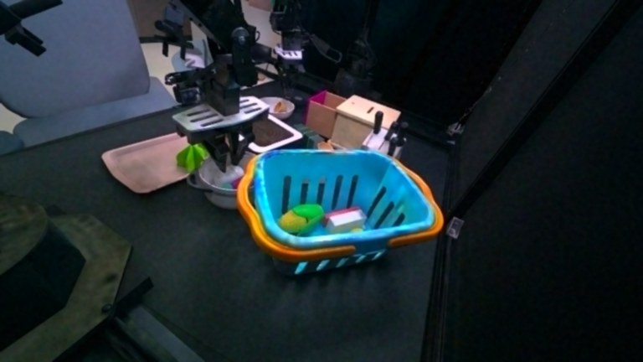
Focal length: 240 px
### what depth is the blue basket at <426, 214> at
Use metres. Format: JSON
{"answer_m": 0.334}

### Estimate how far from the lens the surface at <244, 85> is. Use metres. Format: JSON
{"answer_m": 0.337}

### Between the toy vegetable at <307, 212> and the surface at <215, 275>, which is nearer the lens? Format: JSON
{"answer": "surface at <215, 275>"}

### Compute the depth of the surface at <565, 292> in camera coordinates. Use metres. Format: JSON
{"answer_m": 0.188}

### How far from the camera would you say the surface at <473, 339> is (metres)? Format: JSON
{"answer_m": 0.267}

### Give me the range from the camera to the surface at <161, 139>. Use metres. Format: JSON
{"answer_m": 0.521}

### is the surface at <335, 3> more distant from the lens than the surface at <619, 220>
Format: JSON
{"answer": true}

